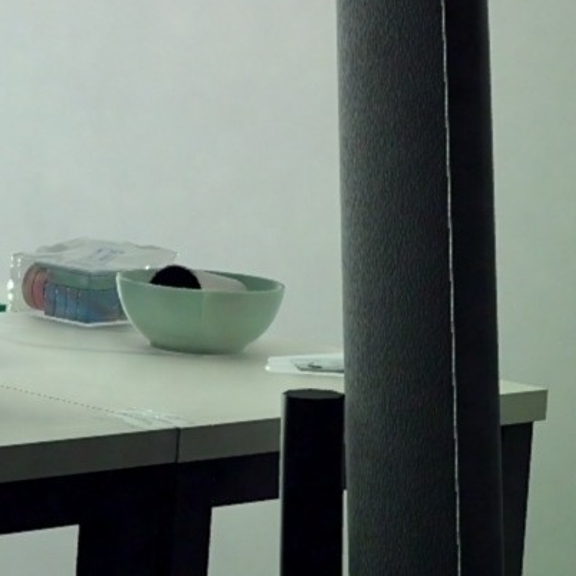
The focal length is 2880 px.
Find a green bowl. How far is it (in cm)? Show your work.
Position in the image: (201, 310)
Endpoints: (121, 305), (275, 318)
Size in the image = sqrt((275 - 121)**2 + (318 - 305)**2) = 155 px
Actual size ~ 12.5 cm
Distance = focal length * actual size / size in the image = 2880 * 12.5 / 155 = 232.3 cm
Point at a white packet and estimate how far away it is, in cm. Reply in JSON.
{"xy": [325, 360], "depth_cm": 229.8}
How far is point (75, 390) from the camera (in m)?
2.132
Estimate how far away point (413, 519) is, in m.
1.663
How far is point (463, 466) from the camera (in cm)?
157.3
